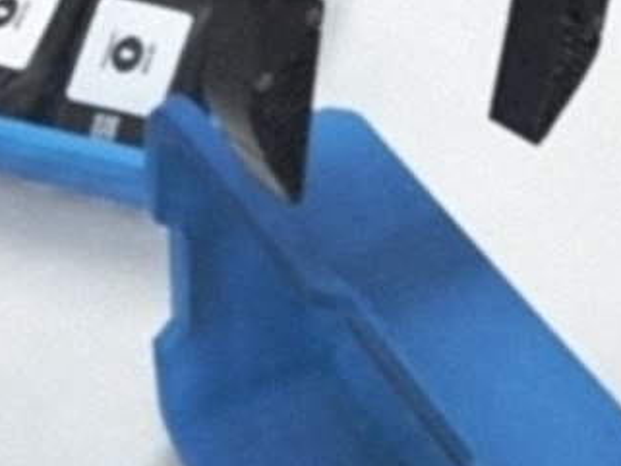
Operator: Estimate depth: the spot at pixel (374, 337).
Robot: 502 mm
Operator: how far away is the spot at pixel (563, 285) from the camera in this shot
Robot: 795 mm
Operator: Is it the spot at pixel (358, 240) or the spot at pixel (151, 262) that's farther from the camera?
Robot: the spot at pixel (151, 262)
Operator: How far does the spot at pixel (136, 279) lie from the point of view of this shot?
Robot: 809 mm
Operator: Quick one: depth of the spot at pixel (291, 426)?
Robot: 731 mm
